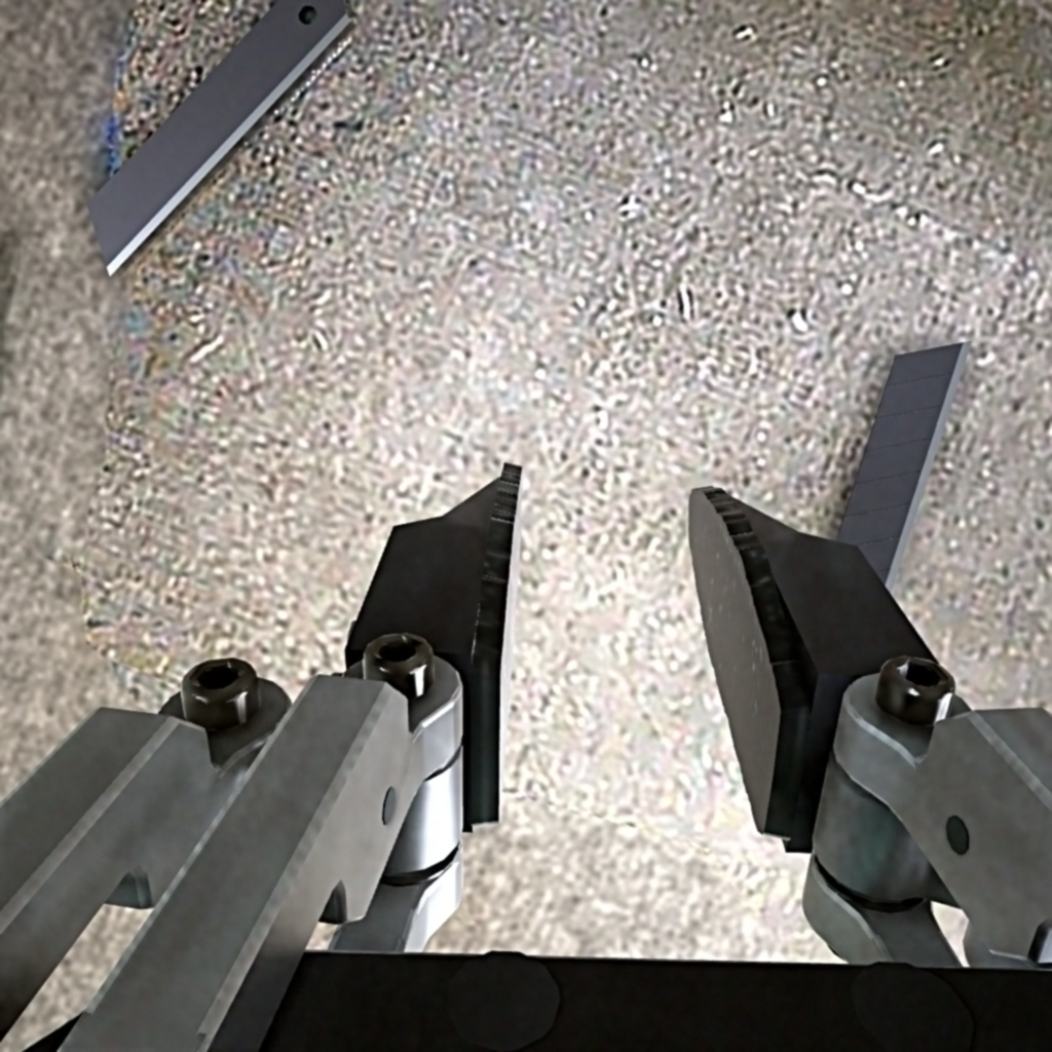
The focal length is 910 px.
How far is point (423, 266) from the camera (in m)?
0.245
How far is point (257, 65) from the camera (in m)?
0.243
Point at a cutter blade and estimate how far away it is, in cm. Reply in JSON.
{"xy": [117, 222], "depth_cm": 24.4}
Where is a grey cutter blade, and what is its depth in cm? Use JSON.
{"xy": [887, 532], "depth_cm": 24.0}
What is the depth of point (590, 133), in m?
0.245
